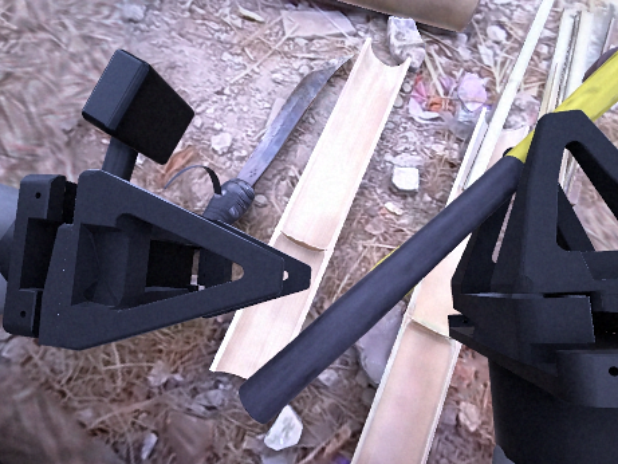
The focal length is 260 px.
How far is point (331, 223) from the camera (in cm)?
34.5
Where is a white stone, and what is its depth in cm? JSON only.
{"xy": [278, 439], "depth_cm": 28.3}
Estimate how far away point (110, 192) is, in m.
0.10
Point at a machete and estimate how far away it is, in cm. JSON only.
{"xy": [240, 189], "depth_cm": 31.8}
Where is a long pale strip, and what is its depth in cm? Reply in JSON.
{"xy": [583, 48], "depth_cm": 45.7}
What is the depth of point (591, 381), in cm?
6.8
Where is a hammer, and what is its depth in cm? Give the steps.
Position in the image: (357, 313)
Edges: (246, 410), (525, 159)
Size in the image = sqrt((525 - 246)^2 + (410 - 159)^2) = 375 px
Physical size ≈ 16.5 cm
Distance = focal length * physical size / size in the image = 260 * 16.5 / 375 = 11.4 cm
